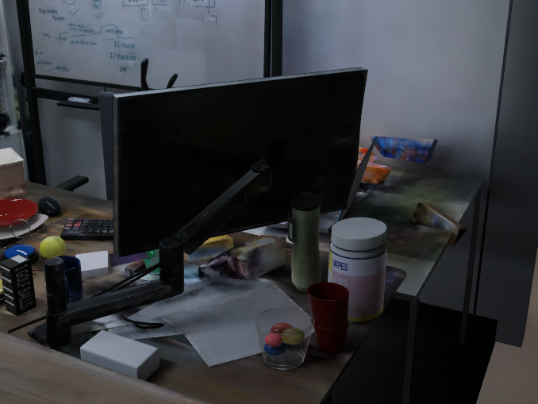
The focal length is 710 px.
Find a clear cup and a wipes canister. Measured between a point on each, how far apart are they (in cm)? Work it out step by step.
Clear cup: pixel (277, 352), depth ≈ 134.0 cm
Wipes canister: pixel (355, 248), depth ≈ 143.7 cm
Gap in the image plane ≈ 24.7 cm
Depth gap = 143.7 - 134.0 = 9.7 cm
Distance = sqrt(gap in the image plane^2 + depth gap^2) = sqrt(24.7^2 + 9.7^2) = 26.5 cm
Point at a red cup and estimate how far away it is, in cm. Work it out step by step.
Location: (331, 340)
Edge pixels: (328, 282), (328, 353)
Apparent size = 353 - 282 = 71 px
Real size ≈ 13.7 cm
Distance from the camera = focal length * real size / apparent size = 710 * 13.7 / 71 = 137.0 cm
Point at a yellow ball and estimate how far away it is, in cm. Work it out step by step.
Location: (54, 249)
Edge pixels: (39, 250), (64, 243)
Apparent size = sqrt((64 - 39)^2 + (250 - 243)^2) = 26 px
Real size ≈ 6.3 cm
Distance from the camera = focal length * real size / apparent size = 710 * 6.3 / 26 = 172.0 cm
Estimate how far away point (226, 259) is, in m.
1.71
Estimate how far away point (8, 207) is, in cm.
205.6
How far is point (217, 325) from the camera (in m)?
1.50
